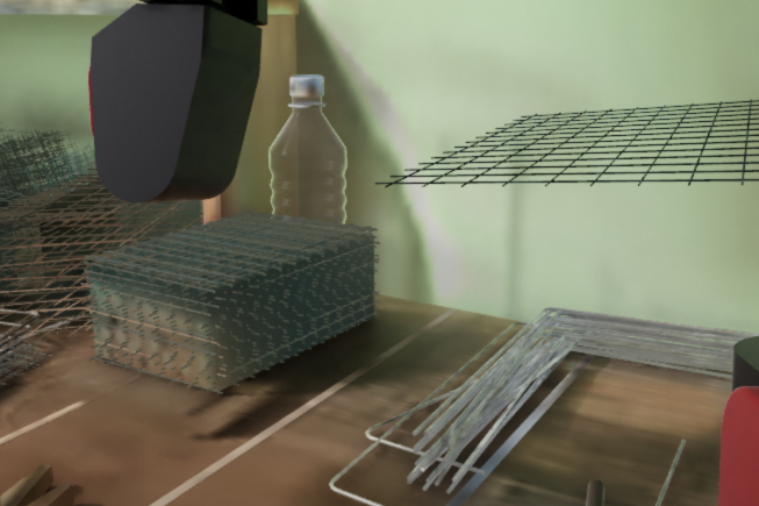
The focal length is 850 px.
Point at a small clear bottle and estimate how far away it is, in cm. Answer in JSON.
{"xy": [309, 187], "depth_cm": 51.0}
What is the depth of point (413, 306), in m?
0.531
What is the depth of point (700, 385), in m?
0.419
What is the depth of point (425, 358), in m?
0.450
